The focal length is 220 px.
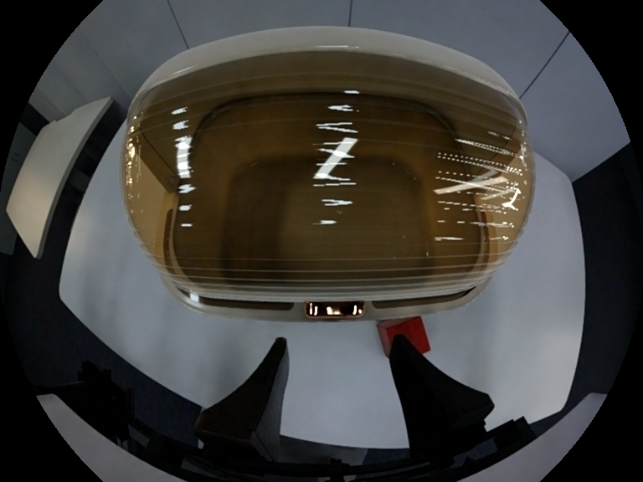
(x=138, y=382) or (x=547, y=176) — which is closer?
(x=547, y=176)

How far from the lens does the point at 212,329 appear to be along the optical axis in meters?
0.287

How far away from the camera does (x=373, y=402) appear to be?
0.854ft

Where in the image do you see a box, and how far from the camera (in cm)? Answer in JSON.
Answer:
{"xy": [415, 176], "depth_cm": 8.6}

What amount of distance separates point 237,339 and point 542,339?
584 millimetres

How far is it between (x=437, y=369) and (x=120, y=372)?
1.783 meters

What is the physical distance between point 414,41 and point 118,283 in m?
0.527

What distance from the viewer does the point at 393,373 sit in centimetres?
11.2

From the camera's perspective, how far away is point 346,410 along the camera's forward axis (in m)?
0.258

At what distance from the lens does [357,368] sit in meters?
0.275

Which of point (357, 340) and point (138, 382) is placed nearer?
point (357, 340)

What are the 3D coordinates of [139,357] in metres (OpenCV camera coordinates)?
(-0.323, 0.207, 0.265)

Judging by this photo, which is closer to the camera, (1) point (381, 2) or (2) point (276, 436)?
(2) point (276, 436)

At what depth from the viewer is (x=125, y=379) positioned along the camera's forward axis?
853 mm

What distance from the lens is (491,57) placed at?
239mm

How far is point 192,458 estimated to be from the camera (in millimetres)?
192

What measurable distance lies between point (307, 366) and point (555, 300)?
543 mm

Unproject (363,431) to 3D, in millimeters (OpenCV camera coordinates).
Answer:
(64, 286, 247)
